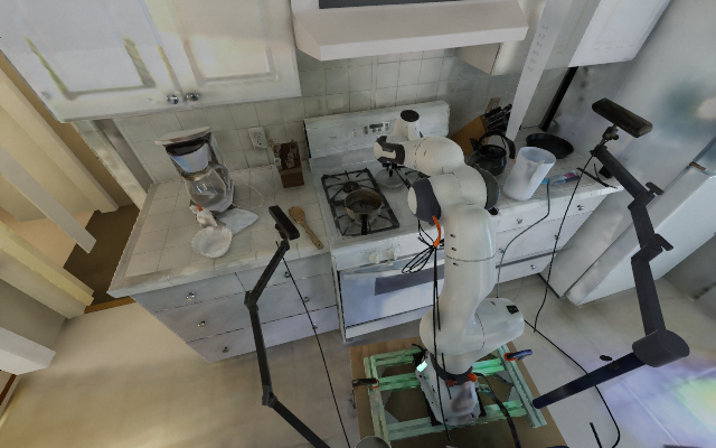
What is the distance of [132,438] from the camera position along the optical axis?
1.397m

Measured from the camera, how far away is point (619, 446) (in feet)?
4.505

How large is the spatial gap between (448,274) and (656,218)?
1361mm

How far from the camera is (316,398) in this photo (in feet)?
4.981

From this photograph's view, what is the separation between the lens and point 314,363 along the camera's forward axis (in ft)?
5.386

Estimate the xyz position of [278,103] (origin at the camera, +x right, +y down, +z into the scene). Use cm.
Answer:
(-36.8, -55.4, 126.3)

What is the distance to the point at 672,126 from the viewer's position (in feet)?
3.820

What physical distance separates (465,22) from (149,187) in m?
1.549

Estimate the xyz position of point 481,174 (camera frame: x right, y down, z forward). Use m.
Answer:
(0.295, -0.119, 0.653)

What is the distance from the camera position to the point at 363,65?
1246mm

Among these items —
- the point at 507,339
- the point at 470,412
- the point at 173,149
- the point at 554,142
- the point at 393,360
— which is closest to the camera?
the point at 507,339

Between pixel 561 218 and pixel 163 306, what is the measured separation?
1954 millimetres

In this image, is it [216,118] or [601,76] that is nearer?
[216,118]

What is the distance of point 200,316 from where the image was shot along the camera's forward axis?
1212mm

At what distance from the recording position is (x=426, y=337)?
640 mm

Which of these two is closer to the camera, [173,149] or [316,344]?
[173,149]

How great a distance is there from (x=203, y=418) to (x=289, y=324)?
671 millimetres
